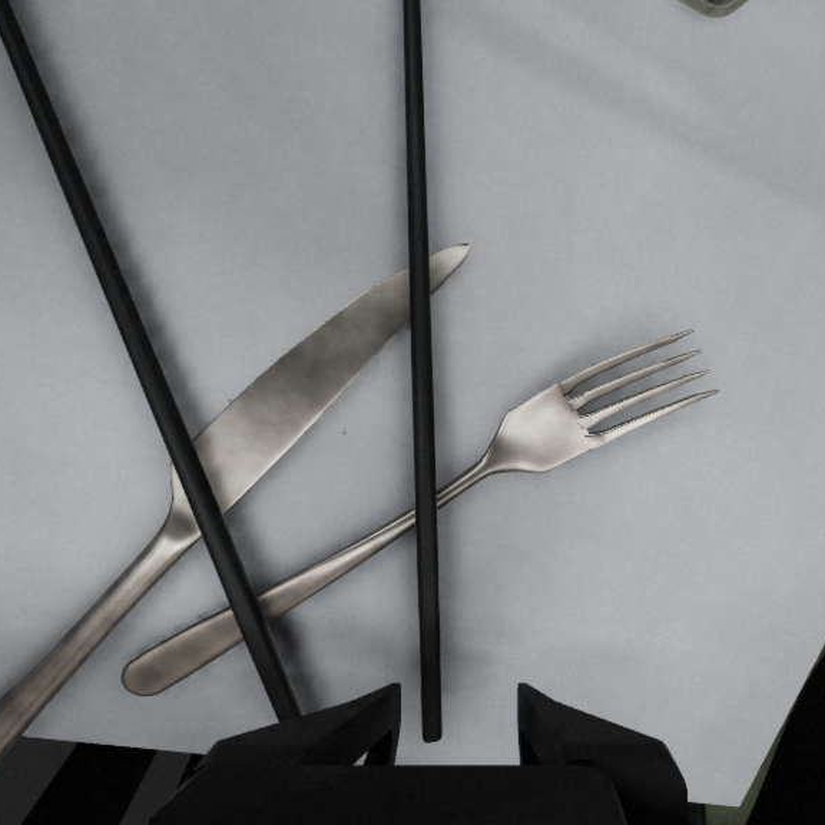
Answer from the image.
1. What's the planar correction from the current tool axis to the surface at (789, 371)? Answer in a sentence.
The alignment correction needed for the surface at (789, 371) in the end effector's frame is 113 millimeters right and 107 millimeters up.
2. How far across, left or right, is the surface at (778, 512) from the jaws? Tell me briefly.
From here, 118 millimeters right.
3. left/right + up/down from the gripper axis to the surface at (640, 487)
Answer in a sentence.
It's 62 millimeters right and 67 millimeters up in the gripper's frame.
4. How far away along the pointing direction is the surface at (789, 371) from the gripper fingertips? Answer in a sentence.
That'd be 12 millimeters.
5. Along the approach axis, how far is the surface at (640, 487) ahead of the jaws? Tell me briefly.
13 millimeters from the fingertips.
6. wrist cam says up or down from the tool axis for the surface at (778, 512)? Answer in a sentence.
It's up.
